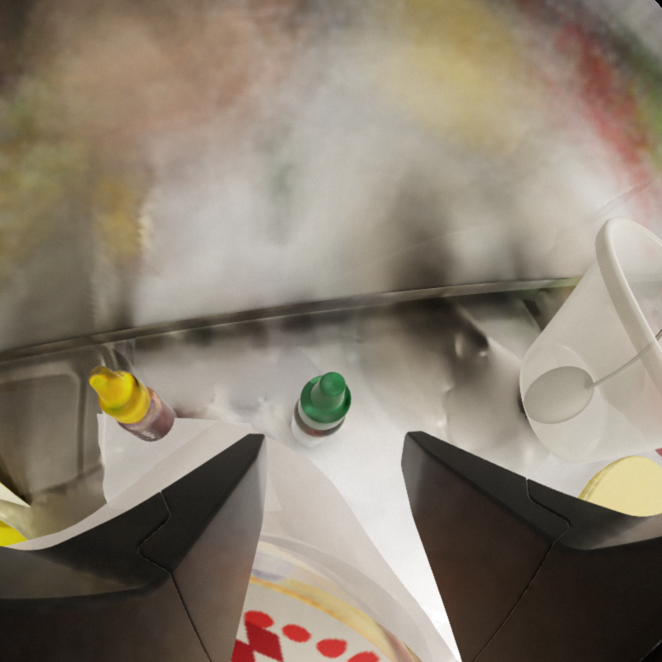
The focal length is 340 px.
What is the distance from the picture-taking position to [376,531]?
15.0 cm

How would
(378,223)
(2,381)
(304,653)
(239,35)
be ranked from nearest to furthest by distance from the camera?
(239,35), (304,653), (378,223), (2,381)

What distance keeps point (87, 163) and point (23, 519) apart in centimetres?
20.5

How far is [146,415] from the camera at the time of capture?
131 millimetres

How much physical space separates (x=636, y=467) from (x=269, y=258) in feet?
0.89

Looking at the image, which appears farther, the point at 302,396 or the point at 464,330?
the point at 464,330

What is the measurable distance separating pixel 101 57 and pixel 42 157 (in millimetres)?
32

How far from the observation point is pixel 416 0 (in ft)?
0.14

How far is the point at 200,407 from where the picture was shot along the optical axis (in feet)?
0.57

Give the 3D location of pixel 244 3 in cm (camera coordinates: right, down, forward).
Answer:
(-1.3, -5.8, 3.9)

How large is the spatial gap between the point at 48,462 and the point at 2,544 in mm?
110

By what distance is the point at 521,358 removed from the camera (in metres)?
0.21

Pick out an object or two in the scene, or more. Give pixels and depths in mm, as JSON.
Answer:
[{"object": "translucent round tub", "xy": [643, 387], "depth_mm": 93}]

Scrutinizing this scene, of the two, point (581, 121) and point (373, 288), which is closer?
point (581, 121)

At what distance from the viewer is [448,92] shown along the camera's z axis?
0.219ft

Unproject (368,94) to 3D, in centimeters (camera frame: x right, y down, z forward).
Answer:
(1.0, -5.5, 6.6)

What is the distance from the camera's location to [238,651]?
64mm

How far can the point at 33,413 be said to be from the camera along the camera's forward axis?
152 millimetres
